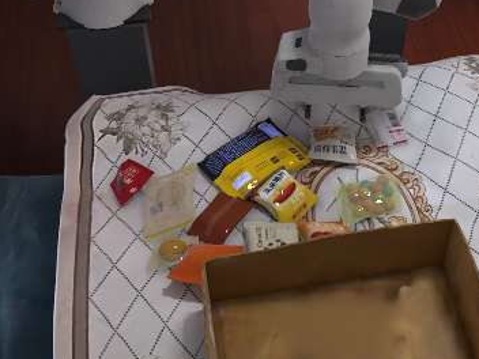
From the camera, how far is the yellow edged snack bag at (180,184)?
A: 1.21 m
B: 0.12 m
C: 0.55 m
D: 0.25 m
A
the white cookie packet at (338,143), width
A: 0.13 m
B: 0.25 m
C: 0.07 m
C
